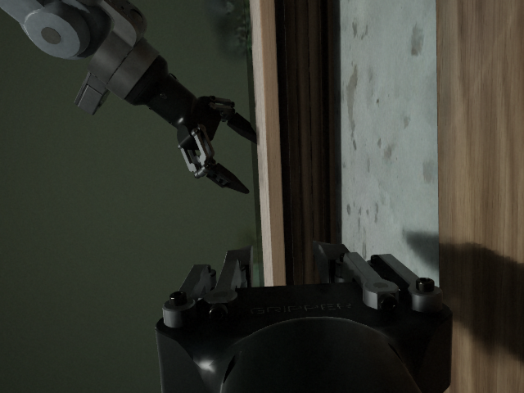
Exercise: find the lateral displacement from the fingertips to the spot at x=305, y=91. (in centimetres)
4.1 centimeters to the right
the 3d offset from hand to the spot at x=271, y=255 in hand frame
(in centimetres)
0.1 centimeters to the left, 6.5 centimeters down, 18.2 centimeters forward
Specify the displacement of the fingertips to the spot at x=63, y=51, resolved along the gripper's left-right, up-down and forward-back axes. (in centimetres)
22.8 centimeters to the left, 15.6 centimeters up, 21.1 centimeters forward
Forward gap along the tool axis between gripper tips and the spot at x=305, y=91 in centimetres?
23.7 centimeters
